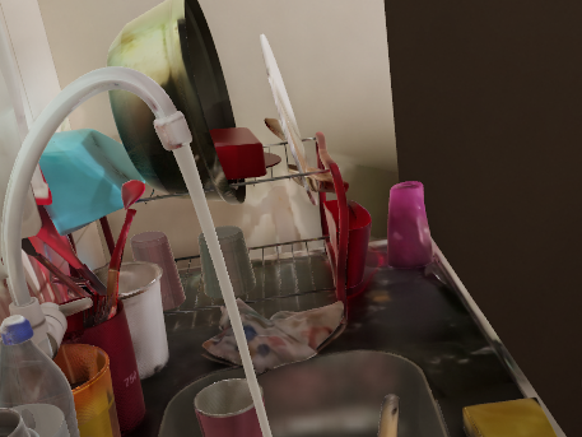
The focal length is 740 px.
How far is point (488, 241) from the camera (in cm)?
138.2
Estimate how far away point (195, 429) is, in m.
0.925
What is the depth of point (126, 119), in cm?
88.4
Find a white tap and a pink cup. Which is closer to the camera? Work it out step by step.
White tap: at (99, 80), depth ≈ 55.1 cm
Pink cup: at (405, 204), depth ≈ 113.4 cm
Depths: 55.1 < 113.4
Answer: white tap
